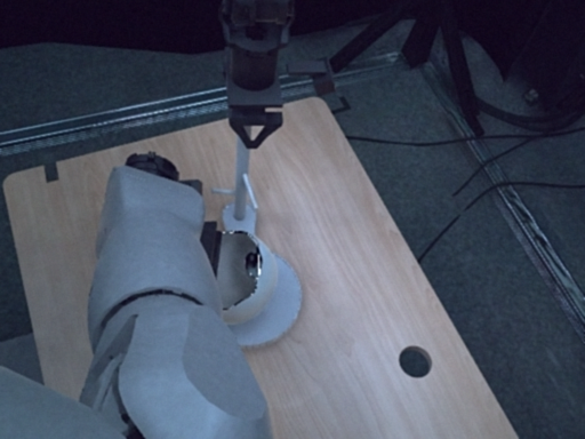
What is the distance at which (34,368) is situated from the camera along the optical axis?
128.9cm

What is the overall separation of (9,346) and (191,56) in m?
1.190

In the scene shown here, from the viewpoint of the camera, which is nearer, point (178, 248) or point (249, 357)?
point (178, 248)

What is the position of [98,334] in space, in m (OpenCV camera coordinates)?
(-0.149, 0.088, 0.488)

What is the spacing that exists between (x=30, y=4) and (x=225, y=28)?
5.078ft

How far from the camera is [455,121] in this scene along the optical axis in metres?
2.008

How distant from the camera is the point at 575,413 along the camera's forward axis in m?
1.585

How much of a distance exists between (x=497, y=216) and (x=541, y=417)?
0.591 meters

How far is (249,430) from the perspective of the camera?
340 mm

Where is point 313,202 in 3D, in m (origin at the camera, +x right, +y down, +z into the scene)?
(0.036, -0.029, 1.093)

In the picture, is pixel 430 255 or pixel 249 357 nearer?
pixel 249 357

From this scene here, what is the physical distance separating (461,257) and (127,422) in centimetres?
157.4

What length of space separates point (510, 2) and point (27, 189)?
1.677m

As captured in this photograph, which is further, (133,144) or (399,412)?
(133,144)

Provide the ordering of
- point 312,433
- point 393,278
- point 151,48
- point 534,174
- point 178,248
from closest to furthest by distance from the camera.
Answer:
point 178,248
point 312,433
point 393,278
point 534,174
point 151,48

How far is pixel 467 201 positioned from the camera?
1.908 m

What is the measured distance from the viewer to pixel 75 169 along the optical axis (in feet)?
3.594

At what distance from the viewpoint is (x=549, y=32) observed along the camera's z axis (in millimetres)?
1989

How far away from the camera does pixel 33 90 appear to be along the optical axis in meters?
2.012

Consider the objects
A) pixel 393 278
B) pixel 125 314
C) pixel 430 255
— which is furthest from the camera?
pixel 430 255

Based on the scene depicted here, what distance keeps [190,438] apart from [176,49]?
1.962m

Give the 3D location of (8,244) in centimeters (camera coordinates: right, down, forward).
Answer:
(-76.8, 6.6, 171.7)

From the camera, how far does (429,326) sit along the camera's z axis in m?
0.982
